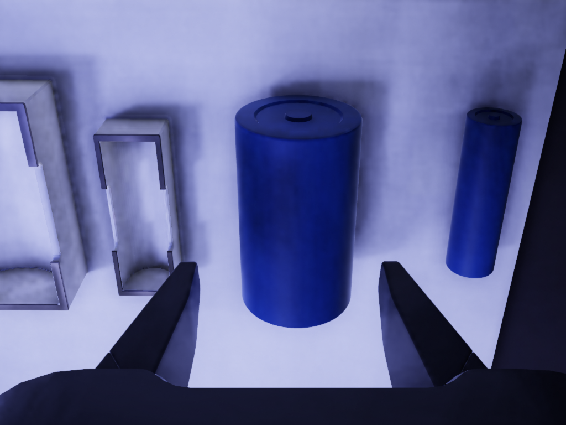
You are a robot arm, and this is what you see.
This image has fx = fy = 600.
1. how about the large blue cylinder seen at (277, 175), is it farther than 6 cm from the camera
yes
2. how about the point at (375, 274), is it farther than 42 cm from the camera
no
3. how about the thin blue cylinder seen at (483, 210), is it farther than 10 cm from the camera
yes
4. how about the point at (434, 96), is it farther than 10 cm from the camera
yes
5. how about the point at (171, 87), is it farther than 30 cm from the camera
no
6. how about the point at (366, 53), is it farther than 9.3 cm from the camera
yes
